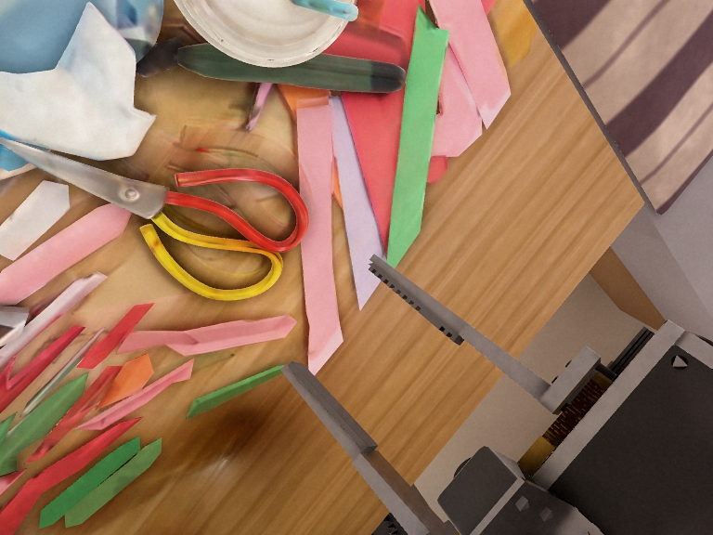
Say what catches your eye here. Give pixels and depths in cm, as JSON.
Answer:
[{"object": "white tissue", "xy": [90, 79], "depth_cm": 27.0}, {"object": "red strip", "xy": [47, 358], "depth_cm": 34.3}, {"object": "orange scrap", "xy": [139, 376], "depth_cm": 38.0}]

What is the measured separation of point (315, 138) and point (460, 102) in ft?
0.410

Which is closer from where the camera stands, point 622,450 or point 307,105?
point 622,450

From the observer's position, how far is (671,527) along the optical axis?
151 millimetres

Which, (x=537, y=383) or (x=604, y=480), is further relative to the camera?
(x=537, y=383)

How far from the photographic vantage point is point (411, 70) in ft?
1.208

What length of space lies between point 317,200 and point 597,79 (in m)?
0.608

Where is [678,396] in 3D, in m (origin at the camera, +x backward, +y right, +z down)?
(-0.159, 0.101, 0.040)

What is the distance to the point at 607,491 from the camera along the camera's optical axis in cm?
15.9

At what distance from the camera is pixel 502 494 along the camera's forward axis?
0.144m

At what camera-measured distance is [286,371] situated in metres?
0.236

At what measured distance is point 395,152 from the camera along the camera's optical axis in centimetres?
39.5

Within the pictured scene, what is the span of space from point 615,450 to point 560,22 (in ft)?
2.318

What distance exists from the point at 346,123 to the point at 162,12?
141mm

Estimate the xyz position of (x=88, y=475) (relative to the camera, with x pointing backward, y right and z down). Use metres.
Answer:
(-0.396, -0.210, 0.163)

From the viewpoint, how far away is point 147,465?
1.362 feet

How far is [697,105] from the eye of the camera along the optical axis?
35.06 inches

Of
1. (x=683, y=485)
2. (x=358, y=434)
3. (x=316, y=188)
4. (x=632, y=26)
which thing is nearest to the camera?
(x=683, y=485)
